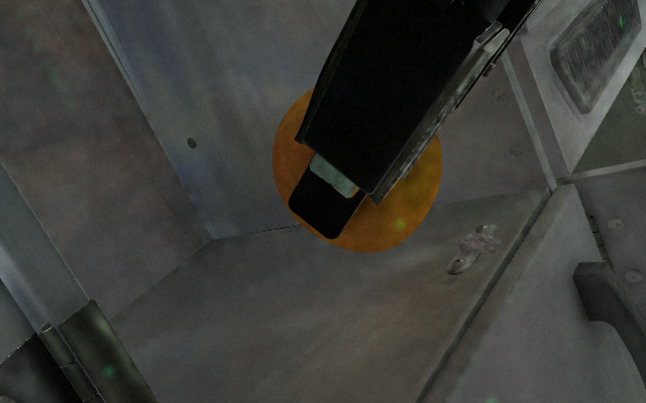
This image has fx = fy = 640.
What is the distance between the camera and the point at [92, 225] (metres)?
about 0.441 meters
Say the depth of the point at [215, 232]. Measure in metres.
about 0.508 meters
Less than 0.2 meters between the lens and the point at [571, 42]?
no
Is the camera closer to the point at [383, 120] than to the point at [366, 303]?
yes
How far away does the point at [71, 84] sit from the point where this was shot (metres)?
about 0.445 meters
Find the distance between the point at [366, 303] and the point at [383, 120]. Measure in metres.
about 0.157 meters
Find the depth of the point at [472, 154]. Measure in metres.
about 0.344 meters
Between the point at [92, 225] and the point at [472, 154], what's the distance (metres)?
about 0.261 meters
